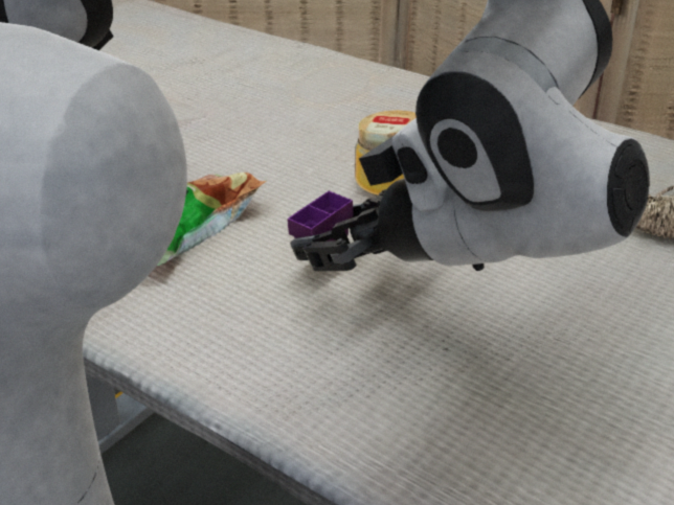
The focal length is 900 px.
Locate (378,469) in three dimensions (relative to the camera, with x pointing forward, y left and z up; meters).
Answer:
(0.671, -0.031, -0.164)

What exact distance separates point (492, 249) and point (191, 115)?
62.3 centimetres

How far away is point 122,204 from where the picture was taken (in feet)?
1.031

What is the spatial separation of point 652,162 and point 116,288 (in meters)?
0.898

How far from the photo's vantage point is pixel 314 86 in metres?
1.293

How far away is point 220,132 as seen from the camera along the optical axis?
116.7cm

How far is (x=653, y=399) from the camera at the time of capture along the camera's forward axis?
2.431 ft

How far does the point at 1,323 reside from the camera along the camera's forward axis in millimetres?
339

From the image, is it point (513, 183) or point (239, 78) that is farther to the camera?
point (239, 78)

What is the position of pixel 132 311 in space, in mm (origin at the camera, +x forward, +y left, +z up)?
(835, 191, -55)

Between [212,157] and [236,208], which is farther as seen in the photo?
[212,157]

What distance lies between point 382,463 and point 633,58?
849 millimetres

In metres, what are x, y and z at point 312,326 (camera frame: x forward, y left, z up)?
(0.820, 0.023, -0.068)

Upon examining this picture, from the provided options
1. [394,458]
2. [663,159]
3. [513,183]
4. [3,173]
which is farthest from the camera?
[663,159]

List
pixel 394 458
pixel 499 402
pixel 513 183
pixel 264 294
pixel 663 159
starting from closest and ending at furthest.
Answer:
pixel 513 183 < pixel 394 458 < pixel 499 402 < pixel 264 294 < pixel 663 159

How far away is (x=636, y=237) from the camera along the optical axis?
3.119ft

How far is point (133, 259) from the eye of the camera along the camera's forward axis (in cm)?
33.0

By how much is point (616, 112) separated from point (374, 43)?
537 mm

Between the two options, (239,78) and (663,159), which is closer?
(663,159)

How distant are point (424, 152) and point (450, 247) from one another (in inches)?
3.11

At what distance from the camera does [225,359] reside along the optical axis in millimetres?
776

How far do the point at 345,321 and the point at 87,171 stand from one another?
1.773 feet

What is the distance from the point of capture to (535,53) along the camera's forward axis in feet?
2.080
